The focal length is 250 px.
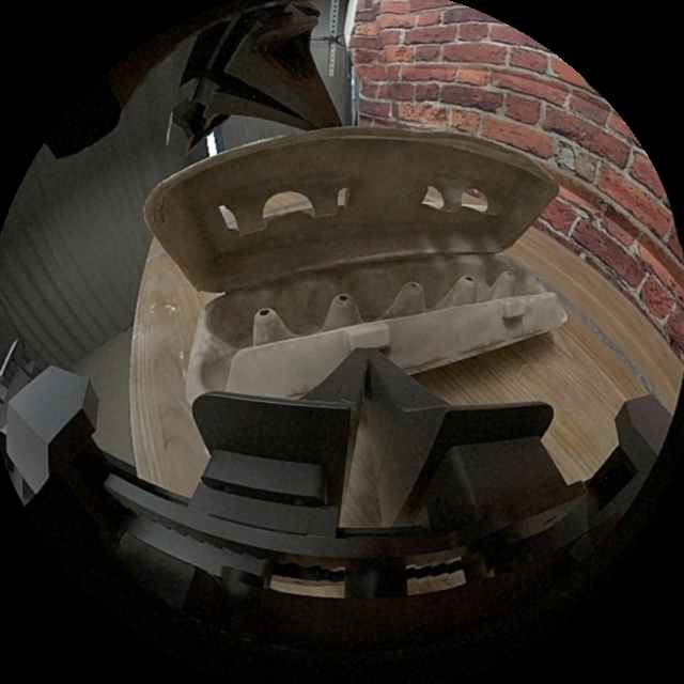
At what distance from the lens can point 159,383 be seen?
0.532 ft

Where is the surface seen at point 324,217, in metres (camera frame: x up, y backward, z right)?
(0.094, -0.171, -0.013)

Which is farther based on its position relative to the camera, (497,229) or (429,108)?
(429,108)

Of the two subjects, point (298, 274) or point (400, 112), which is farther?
point (400, 112)

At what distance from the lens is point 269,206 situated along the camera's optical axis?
1.345ft

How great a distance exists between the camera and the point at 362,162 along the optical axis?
5.05 inches

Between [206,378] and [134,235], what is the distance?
69.59 inches

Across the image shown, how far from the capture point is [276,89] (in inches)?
2.80

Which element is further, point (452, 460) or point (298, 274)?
point (298, 274)

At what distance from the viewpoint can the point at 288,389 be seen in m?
0.109

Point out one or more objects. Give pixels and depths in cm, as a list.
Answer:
- beige egg carton (423,270): 19.9 cm

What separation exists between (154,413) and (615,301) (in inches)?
25.28

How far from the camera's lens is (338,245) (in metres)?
0.185

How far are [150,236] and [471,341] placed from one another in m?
1.878

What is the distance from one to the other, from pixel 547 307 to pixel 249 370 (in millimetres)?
197

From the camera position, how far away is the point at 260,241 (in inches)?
6.91

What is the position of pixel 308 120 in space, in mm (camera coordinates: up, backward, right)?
(121, -96, -18)

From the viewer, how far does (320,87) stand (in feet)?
0.272
